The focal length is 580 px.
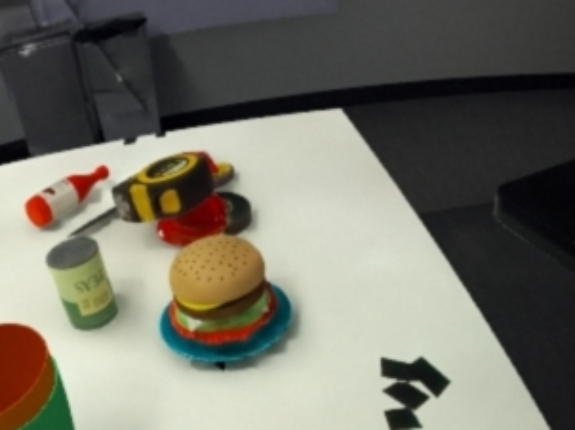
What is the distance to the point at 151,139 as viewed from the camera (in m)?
0.776

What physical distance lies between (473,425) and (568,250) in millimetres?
154

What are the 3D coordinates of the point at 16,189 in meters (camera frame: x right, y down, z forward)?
(-0.345, -0.042, 0.690)

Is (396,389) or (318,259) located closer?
(396,389)

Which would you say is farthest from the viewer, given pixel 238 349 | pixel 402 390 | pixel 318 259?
pixel 318 259

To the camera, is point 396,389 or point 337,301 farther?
point 337,301

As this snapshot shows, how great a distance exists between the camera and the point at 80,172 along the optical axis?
70.9 centimetres

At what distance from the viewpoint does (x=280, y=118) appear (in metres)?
0.800

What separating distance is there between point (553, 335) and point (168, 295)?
1.312 m

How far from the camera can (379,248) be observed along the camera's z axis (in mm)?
507

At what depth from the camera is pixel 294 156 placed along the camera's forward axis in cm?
68.6

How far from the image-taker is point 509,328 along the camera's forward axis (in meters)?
1.497

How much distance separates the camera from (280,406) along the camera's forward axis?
358 millimetres

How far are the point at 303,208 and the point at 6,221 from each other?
1.113ft

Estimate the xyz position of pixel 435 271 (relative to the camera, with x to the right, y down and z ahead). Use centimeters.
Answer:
(12.3, 4.5, 47.3)

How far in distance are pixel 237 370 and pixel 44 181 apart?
44.0cm

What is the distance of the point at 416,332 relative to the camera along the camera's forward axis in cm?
41.0
